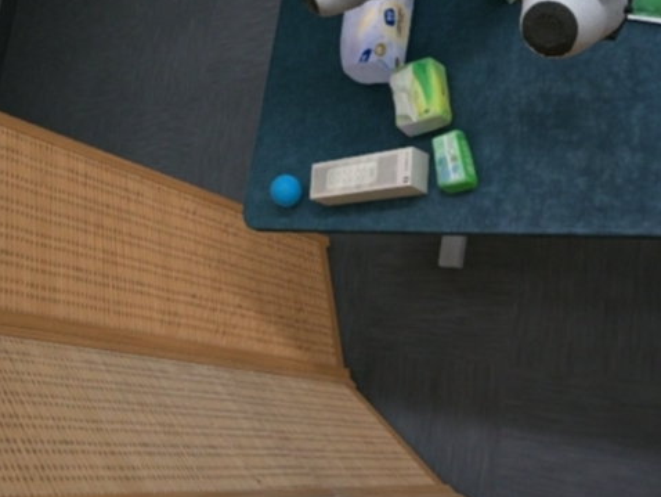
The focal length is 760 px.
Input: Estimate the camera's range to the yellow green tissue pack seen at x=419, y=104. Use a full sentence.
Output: The distance from the camera to the yellow green tissue pack seen at x=419, y=104 is 147 cm.
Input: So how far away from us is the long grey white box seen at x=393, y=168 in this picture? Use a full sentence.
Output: The image puts the long grey white box seen at x=393, y=168 at a depth of 147 cm.
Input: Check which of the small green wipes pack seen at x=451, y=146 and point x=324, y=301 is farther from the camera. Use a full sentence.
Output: Measured from the camera, the farther of the small green wipes pack seen at x=451, y=146 and point x=324, y=301 is point x=324, y=301.
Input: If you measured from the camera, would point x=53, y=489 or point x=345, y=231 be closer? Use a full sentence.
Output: Between point x=53, y=489 and point x=345, y=231, the lens is nearest to point x=53, y=489.
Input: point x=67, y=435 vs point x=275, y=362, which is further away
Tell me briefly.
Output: For point x=67, y=435 versus point x=275, y=362, the deeper object is point x=275, y=362.
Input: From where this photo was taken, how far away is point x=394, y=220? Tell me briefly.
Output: The distance from the camera to point x=394, y=220 is 151 cm.
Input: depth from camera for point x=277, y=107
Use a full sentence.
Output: From where the picture was taken, point x=277, y=107 is about 180 cm away.
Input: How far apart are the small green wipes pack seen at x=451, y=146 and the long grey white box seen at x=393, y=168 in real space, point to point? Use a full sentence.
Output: The estimated distance from the long grey white box seen at x=393, y=168 to the small green wipes pack seen at x=451, y=146 is 12 cm.
